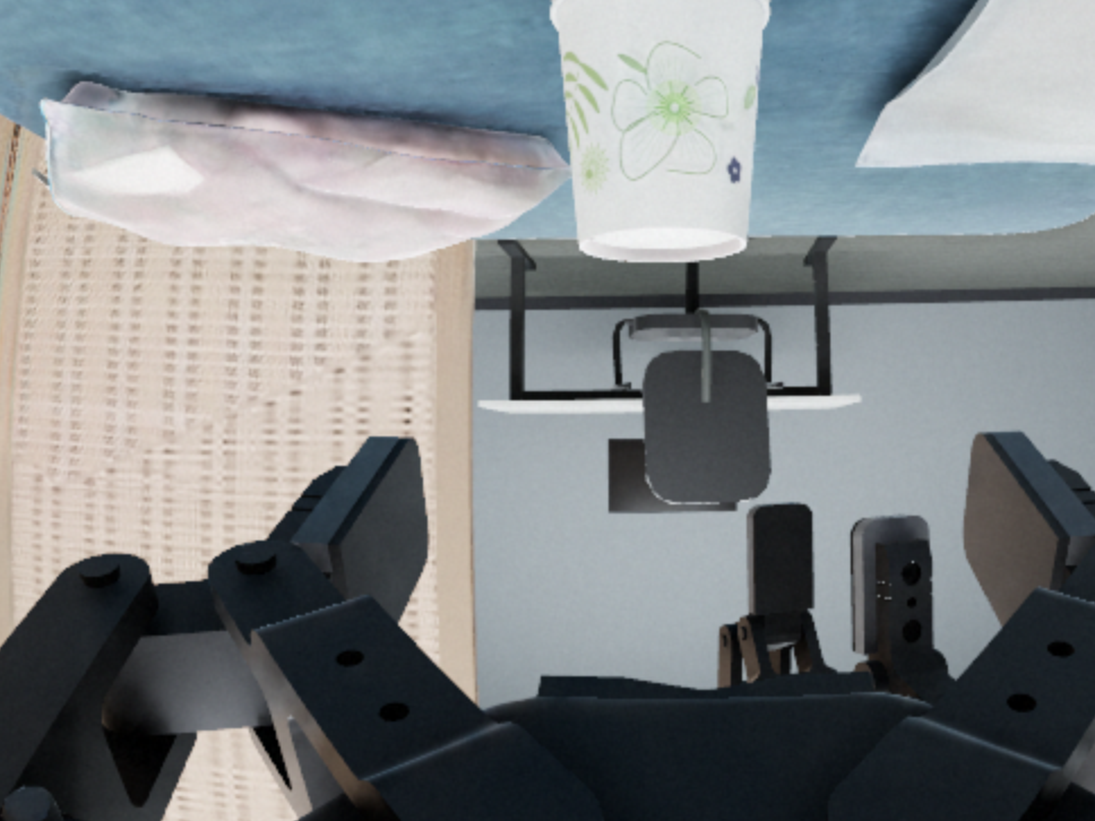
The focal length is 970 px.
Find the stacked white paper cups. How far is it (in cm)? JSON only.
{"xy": [695, 100], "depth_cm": 28.2}
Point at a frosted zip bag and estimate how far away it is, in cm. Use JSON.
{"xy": [166, 193], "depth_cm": 42.7}
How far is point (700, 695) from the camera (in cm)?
8.3
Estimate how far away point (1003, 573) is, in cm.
12.7
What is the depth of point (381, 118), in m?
0.47
